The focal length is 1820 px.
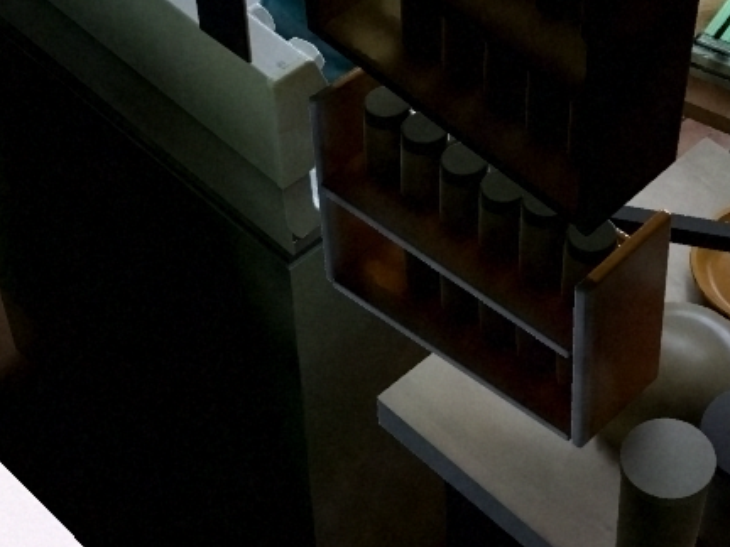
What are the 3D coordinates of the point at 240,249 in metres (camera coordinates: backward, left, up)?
(-2.104, 0.142, 0.028)

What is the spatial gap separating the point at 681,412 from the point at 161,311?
34.24 inches

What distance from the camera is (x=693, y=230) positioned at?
173.2 centimetres

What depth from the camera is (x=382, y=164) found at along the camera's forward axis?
1602 millimetres

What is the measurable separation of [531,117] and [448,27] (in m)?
0.097

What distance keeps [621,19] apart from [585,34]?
0.073m

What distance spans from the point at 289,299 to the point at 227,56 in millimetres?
331

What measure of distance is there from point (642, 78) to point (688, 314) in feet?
1.955

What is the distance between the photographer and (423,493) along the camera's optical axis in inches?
103.75

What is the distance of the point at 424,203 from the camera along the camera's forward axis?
1.594m

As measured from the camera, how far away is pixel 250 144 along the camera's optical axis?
6.385 ft

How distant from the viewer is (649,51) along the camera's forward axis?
1.271 metres

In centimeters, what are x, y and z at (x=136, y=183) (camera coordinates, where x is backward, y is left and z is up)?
(-223.5, 27.7, 11.0)

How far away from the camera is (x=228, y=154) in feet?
6.641

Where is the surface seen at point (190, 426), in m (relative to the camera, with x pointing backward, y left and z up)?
(-2.595, 0.244, -0.214)

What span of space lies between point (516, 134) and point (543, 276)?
149mm

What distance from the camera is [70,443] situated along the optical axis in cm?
293.6

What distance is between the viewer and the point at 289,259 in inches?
80.00
